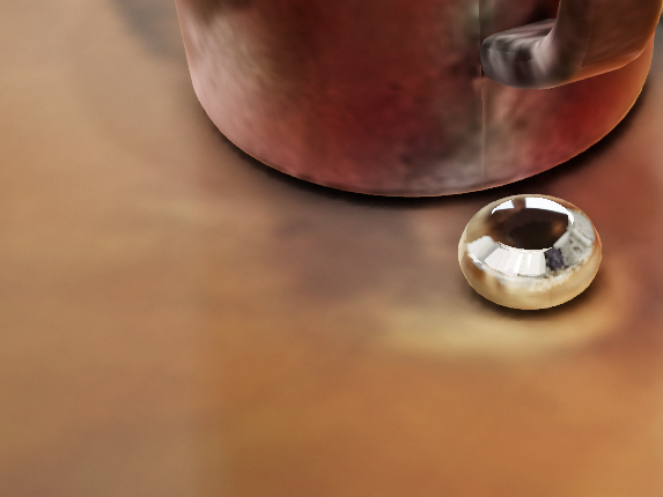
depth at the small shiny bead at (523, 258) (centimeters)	31.5
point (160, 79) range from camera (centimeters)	36.5
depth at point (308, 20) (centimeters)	31.9
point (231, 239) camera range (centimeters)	33.5
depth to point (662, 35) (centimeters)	36.6
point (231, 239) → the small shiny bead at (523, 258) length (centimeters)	4.3
